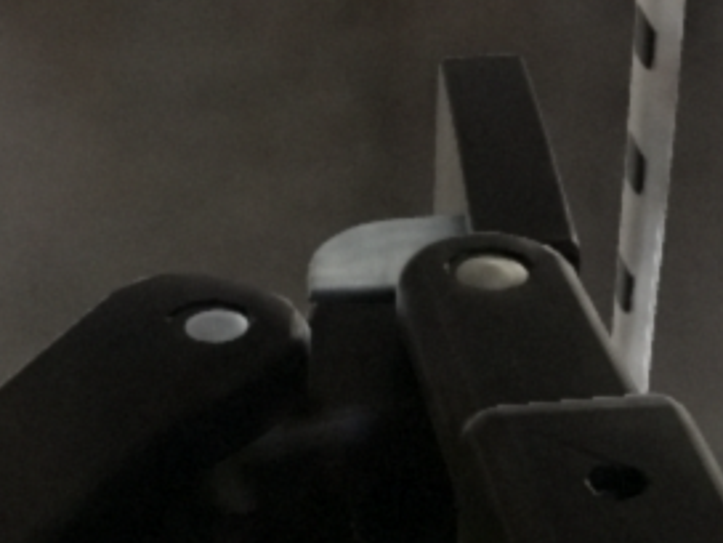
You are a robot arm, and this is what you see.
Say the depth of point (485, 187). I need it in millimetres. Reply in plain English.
About 140 millimeters from the camera.
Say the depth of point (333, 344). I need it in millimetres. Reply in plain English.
About 126 millimeters from the camera.
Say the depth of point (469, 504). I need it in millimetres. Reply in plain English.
About 104 millimeters from the camera.
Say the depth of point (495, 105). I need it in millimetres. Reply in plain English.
About 153 millimeters from the camera.
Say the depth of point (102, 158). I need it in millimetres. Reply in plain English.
About 198 millimeters from the camera.
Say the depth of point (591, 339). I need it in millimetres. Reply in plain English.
About 116 millimeters from the camera.
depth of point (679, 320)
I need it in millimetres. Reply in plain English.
Somewhere near 211 millimeters.
